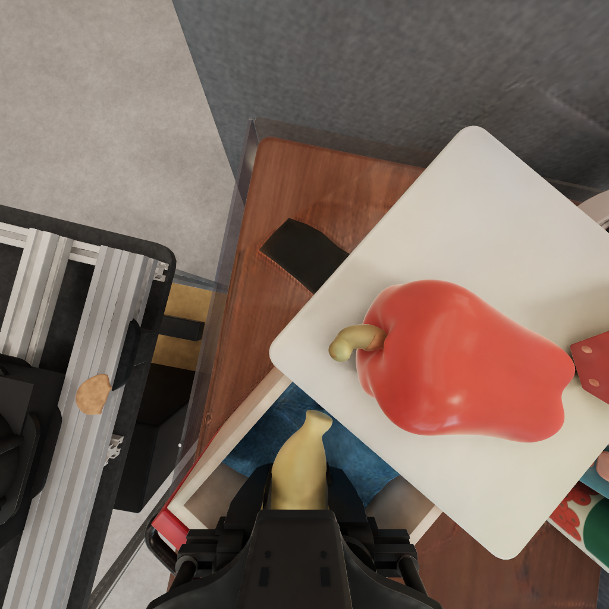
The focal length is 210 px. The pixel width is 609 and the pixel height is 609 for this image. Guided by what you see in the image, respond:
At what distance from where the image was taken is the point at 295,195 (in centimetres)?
20.2

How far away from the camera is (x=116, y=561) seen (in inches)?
13.34

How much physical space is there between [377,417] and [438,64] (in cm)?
25.5

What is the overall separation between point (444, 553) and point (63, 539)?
13.21 inches

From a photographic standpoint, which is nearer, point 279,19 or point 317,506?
point 317,506

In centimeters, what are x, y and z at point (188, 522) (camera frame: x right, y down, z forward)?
(-6.1, 11.5, 11.2)

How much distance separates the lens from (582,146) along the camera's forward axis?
202 millimetres

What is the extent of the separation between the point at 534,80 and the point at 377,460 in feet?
1.004

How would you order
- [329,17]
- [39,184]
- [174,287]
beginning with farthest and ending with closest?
[39,184] → [174,287] → [329,17]

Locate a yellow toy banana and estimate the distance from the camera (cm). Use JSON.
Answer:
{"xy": [298, 490], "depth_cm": 11.4}

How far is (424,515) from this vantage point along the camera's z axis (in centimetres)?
11.4

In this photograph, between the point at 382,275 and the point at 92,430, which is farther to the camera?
the point at 92,430

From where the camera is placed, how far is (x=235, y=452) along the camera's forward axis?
0.491 ft

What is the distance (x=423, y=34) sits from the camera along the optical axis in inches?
5.88

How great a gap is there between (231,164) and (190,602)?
1.185ft

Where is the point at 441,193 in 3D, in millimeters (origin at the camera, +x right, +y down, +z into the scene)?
(65, -52, 100)

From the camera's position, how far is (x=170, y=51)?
0.882m

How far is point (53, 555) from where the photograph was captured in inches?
7.05
